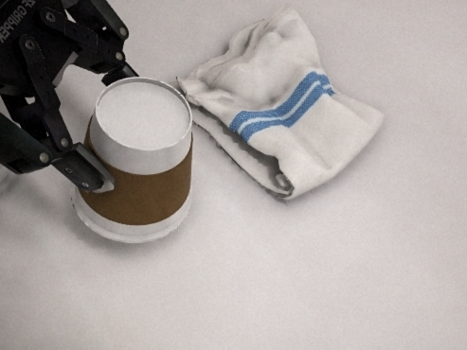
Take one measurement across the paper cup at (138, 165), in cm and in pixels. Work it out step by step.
Actual span: about 11.5 cm
Endpoints: (117, 240), (163, 82)
Apparent span = sqrt((163 - 117)^2 + (240 - 82)^2) = 165 px
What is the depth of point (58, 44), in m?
0.369
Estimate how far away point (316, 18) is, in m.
0.681
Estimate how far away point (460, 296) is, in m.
0.528
